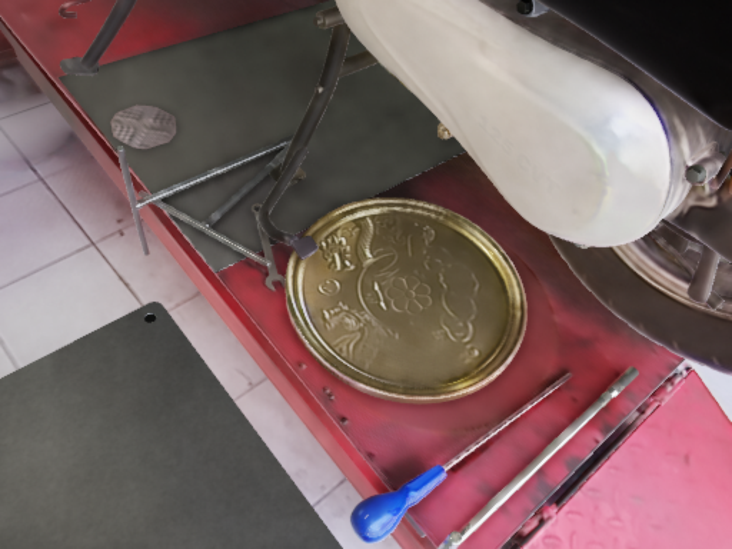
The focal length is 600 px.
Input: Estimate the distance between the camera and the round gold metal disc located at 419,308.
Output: approx. 65.5 cm
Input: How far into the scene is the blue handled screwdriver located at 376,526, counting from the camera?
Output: approx. 49.1 cm
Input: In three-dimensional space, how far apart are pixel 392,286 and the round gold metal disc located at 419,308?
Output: approx. 3.9 cm
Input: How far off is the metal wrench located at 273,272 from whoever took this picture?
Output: approx. 65.7 cm
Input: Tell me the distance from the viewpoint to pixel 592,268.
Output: approx. 60.7 cm
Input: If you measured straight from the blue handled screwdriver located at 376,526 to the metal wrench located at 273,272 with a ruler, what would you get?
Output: approx. 28.8 cm
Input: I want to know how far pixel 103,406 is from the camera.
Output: approx. 58.4 cm
